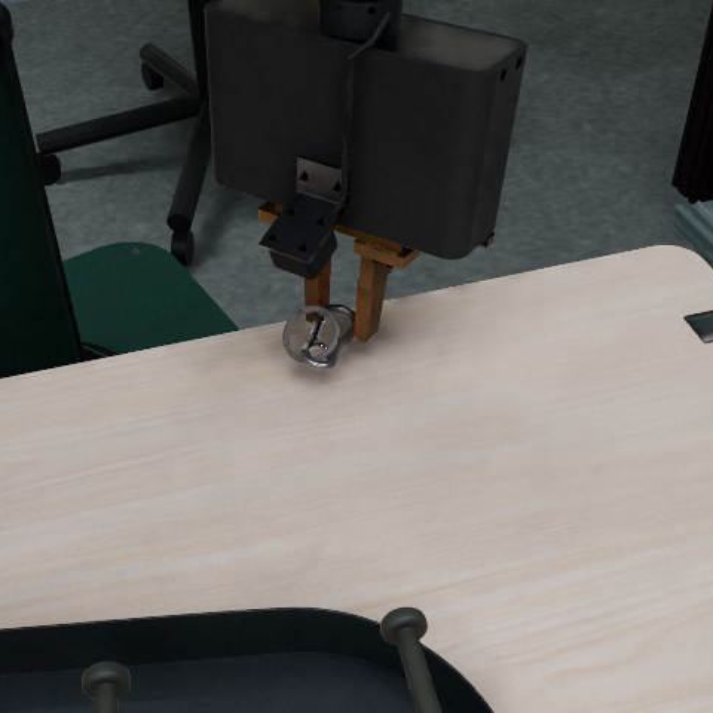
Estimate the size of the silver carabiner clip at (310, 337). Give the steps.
True size ≈ 3.7 cm
Edge pixels: (282, 337), (355, 337)
Apparent size = 355 − 282 = 73 px
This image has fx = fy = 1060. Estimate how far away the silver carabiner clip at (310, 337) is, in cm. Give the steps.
Distance from the camera = focal length × true size / apparent size = 1060 × 3.7 / 73 = 53.7 cm
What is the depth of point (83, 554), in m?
0.469
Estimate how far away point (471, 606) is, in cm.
43.6
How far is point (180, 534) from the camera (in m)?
0.474
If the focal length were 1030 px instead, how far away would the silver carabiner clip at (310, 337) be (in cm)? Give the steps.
Distance from the camera = focal length × true size / apparent size = 1030 × 3.7 / 73 = 52.2 cm
